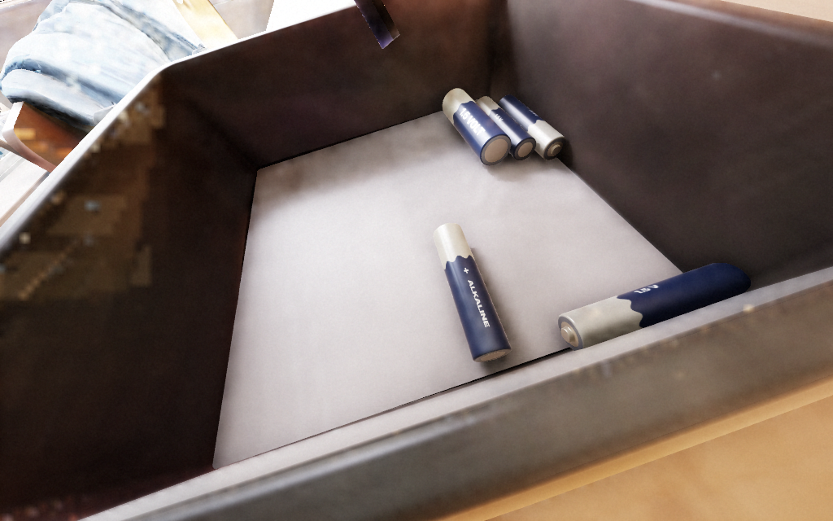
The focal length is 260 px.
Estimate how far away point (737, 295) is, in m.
0.062
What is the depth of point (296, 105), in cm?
13.3
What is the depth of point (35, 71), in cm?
22.6
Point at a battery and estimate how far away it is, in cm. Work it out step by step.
Pixel: (453, 252)
Opposite edges: (448, 223), (494, 359)
Size in the image = sqrt((494 - 448)^2 + (359 - 223)^2) = 144 px
Physical size ≈ 4.3 cm
Depth = focal length * physical size / size in the image = 260 * 4.3 / 144 = 7.8 cm
